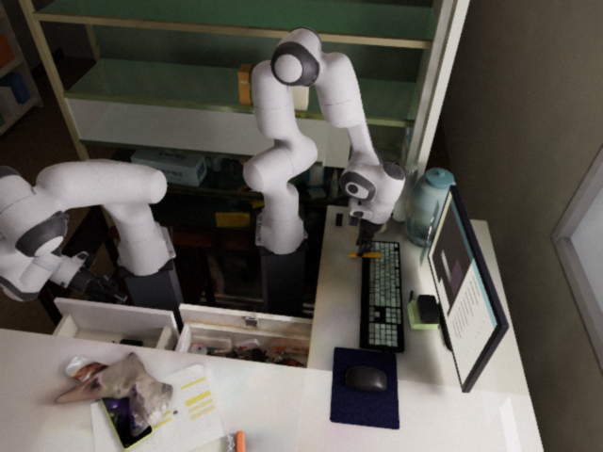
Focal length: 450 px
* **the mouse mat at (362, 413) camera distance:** 3.8 ft.
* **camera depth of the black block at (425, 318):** 4.3 ft.
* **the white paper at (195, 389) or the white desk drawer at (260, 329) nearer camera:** The white paper.
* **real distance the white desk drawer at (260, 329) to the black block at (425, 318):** 1.7 ft.
